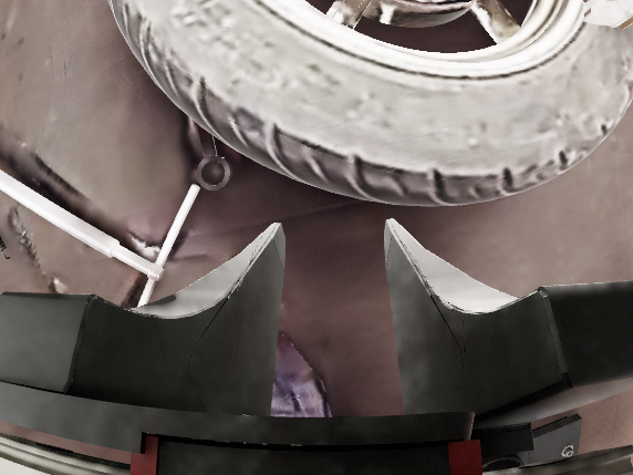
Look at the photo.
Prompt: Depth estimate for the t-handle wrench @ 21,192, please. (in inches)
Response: 10.8 in.

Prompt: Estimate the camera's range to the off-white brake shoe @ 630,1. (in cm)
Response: 16.9 cm.

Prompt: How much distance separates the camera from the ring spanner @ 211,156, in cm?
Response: 27.7 cm.

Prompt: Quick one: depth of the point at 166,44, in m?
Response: 0.163 m.

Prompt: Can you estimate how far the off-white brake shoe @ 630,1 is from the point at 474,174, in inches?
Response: 6.9 in.

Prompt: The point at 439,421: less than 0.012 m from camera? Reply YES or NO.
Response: NO.

